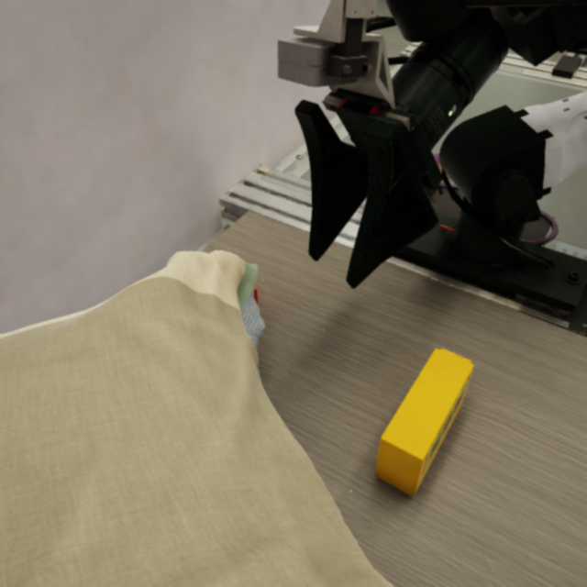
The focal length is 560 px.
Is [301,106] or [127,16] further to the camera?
[127,16]

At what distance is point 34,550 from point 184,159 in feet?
1.569

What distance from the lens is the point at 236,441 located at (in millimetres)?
265

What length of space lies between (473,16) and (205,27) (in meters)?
0.283

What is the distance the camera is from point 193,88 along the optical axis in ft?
1.911

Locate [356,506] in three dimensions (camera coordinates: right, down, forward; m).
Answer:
(0.046, 0.156, 0.409)

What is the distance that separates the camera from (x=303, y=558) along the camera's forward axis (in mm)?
207

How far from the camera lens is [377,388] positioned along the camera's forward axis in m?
0.483

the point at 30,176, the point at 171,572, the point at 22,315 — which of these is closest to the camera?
the point at 171,572

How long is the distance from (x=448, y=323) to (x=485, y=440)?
0.127 m

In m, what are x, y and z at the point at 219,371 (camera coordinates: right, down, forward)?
(-0.042, 0.044, 0.316)

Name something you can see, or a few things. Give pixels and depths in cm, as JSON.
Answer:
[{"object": "yellow-orange block", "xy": [418, 435], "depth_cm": 38.7}]

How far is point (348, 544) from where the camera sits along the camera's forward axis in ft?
0.807

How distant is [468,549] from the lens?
38.5cm

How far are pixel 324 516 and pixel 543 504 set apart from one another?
22.9 centimetres

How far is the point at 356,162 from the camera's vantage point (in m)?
0.446

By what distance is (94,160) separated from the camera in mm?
509

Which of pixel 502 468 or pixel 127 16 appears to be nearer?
pixel 502 468
